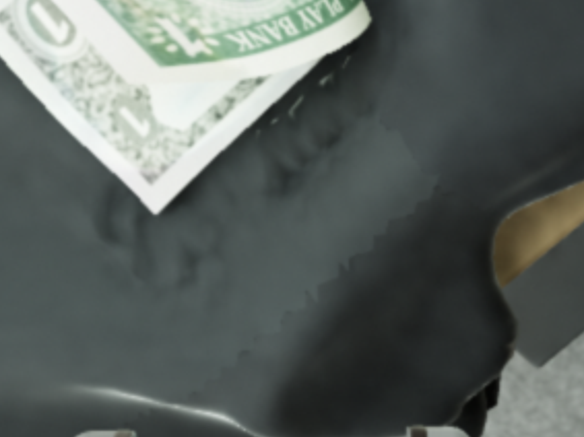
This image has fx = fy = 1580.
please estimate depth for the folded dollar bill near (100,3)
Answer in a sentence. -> The range from the camera to the folded dollar bill near (100,3) is 347 mm.
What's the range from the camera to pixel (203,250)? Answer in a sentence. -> In camera coordinates, pixel (203,250) has a depth of 397 mm.
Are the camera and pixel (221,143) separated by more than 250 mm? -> Yep
